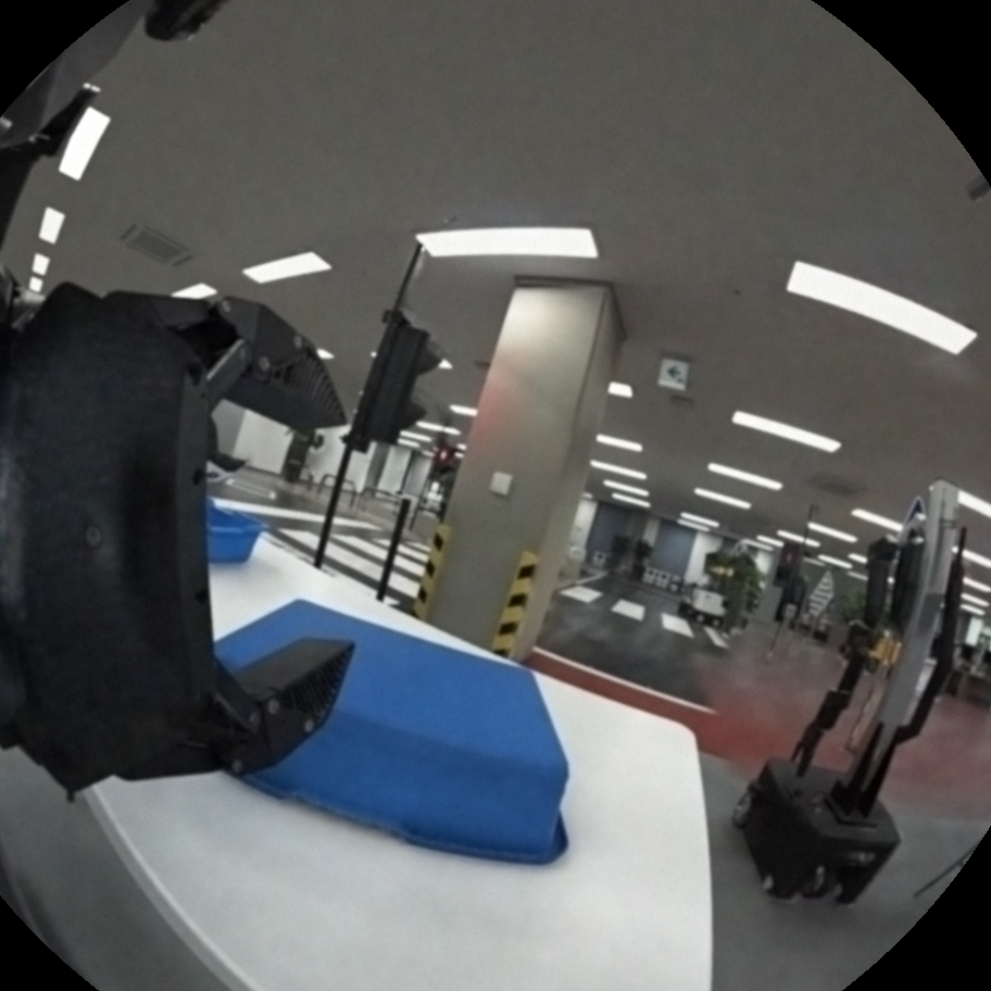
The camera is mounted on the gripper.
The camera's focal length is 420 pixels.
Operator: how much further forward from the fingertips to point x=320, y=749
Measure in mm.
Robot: 35 millimeters
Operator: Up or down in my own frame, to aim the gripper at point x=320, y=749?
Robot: down
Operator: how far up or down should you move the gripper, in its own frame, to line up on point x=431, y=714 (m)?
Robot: down by 0.128 meters
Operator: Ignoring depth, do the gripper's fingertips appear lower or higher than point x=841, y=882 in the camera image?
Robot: higher
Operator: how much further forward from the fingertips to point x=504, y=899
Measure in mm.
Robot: 6 millimeters
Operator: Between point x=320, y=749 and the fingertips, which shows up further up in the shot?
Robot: the fingertips
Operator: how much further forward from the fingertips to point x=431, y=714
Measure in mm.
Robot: 81 millimeters
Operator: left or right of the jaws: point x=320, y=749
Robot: left
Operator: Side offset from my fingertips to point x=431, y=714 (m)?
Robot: right by 0.023 meters
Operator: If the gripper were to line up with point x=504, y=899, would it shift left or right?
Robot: right
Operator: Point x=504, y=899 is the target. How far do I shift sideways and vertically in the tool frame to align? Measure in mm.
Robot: right by 83 millimeters / down by 231 millimeters
